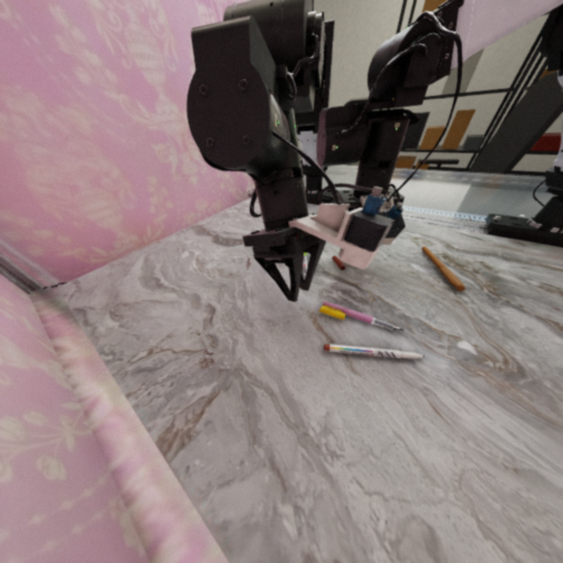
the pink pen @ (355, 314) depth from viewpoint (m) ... 0.289
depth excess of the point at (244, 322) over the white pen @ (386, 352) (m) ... 0.063
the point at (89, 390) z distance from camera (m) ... 0.241
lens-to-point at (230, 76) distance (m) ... 0.104
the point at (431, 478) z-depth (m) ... 0.164
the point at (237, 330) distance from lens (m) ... 0.294
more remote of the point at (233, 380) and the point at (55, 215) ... point at (55, 215)
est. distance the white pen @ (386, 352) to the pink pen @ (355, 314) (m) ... 0.067
